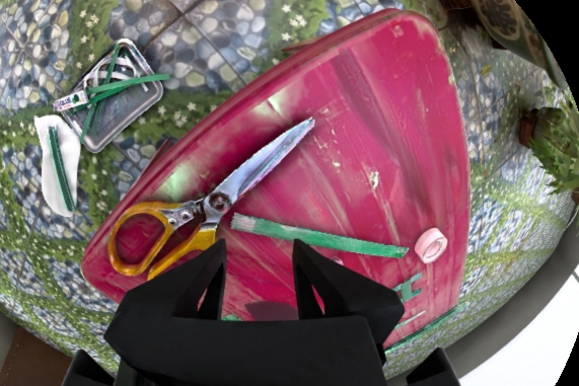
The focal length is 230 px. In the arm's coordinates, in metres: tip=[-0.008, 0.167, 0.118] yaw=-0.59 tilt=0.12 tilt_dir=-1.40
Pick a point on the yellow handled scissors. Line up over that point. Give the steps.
Yellow handled scissors: pixel (242, 182)
Spot straight below the gripper: (253, 201)
Gap right in the image ≈ -0.007 m
Gap up in the image ≈ 0.022 m
Image right, in the arm's axes = (cos(yaw), sin(yaw)) = (cos(-0.59), sin(-0.59)) = (0.831, -0.556)
Image up, in the arm's axes = (-sin(yaw), cos(yaw)) = (0.556, 0.831)
Move = gap right * image right + gap up * image up = -0.007 * (0.831, -0.556) + 0.022 * (0.556, 0.831) = (0.006, 0.022) m
New position = tip + move = (-0.008, 0.167) + (0.006, 0.022) = (-0.002, 0.189) m
Length of the move = sqrt(0.006^2 + 0.022^2) = 0.023 m
Lined up already (within 0.02 m)? 0.023 >= 0.02, so no
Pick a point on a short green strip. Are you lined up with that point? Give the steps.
Short green strip: pixel (363, 245)
Spot straight below the gripper: (253, 201)
Gap right in the image ≈ 0.107 m
Gap up in the image ≈ -0.051 m
Image right, in the arm's axes = (cos(yaw), sin(yaw)) = (cos(-0.59), sin(-0.59)) = (0.831, -0.556)
Image up, in the arm's axes = (-sin(yaw), cos(yaw)) = (0.556, 0.831)
Move = gap right * image right + gap up * image up = 0.107 * (0.831, -0.556) + (-0.051) * (0.556, 0.831) = (0.061, -0.102) m
New position = tip + move = (-0.008, 0.167) + (0.061, -0.102) = (0.053, 0.065) m
Length of the move = sqrt(0.061^2 + (-0.102)^2) = 0.119 m
Lined up (within 0.02 m)? 0.119 >= 0.02, so no
